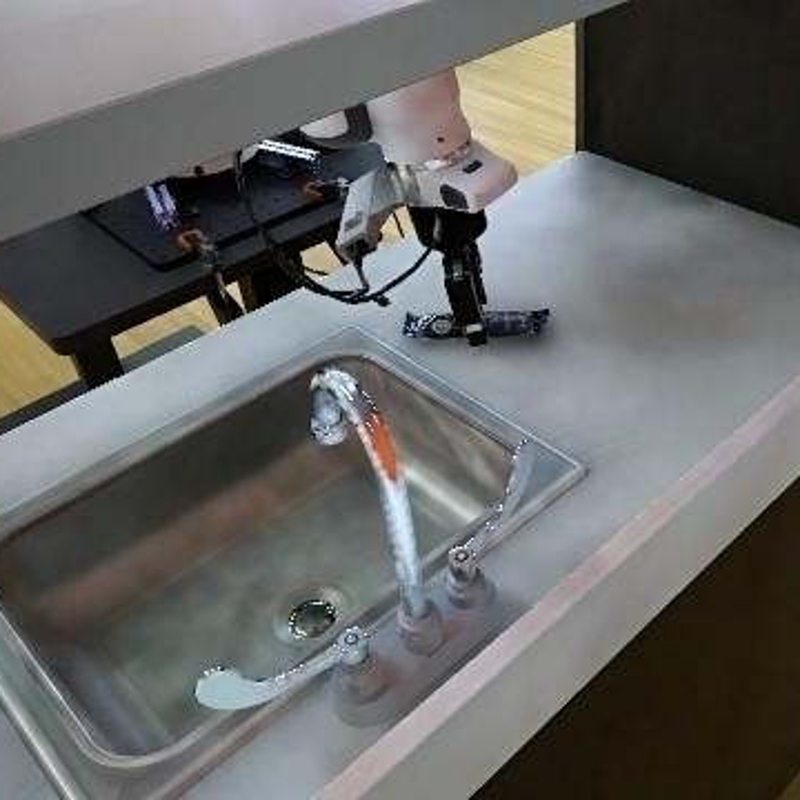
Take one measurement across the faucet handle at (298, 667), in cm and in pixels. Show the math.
Physical size ~ 11.5 cm
Endpoints: (196, 697), (368, 648)
Size in the image = sqrt((368 - 196)**2 + (697 - 648)**2) = 179 px
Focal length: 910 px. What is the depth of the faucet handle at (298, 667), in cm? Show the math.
Distance from the camera = focal length * physical size / size in the image = 910 * 11.5 / 179 = 58.5 cm
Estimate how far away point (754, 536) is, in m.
0.81
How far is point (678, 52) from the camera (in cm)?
118.1
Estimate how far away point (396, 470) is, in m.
0.56
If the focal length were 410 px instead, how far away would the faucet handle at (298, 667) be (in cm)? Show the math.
Distance from the camera = focal length * physical size / size in the image = 410 * 11.5 / 179 = 26.3 cm
